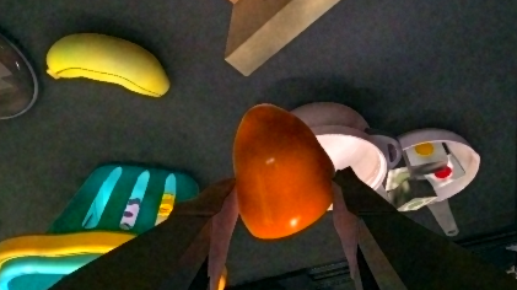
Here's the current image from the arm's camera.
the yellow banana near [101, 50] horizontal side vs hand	left
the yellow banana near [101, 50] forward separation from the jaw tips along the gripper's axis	15.6 centimetres
